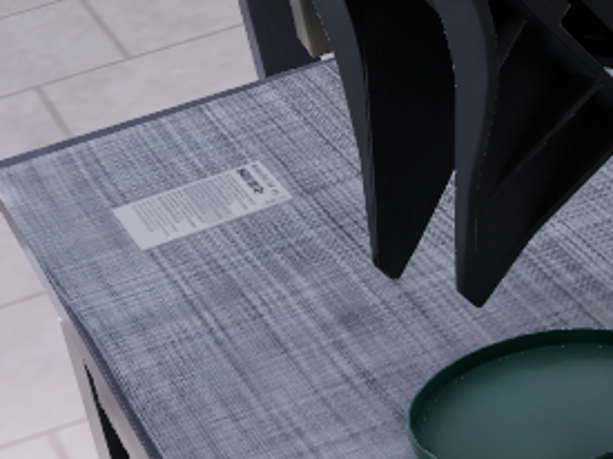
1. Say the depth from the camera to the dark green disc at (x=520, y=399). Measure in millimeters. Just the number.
783
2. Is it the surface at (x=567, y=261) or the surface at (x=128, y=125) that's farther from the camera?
surface at (x=128, y=125)
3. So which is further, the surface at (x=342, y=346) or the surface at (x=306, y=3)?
surface at (x=306, y=3)
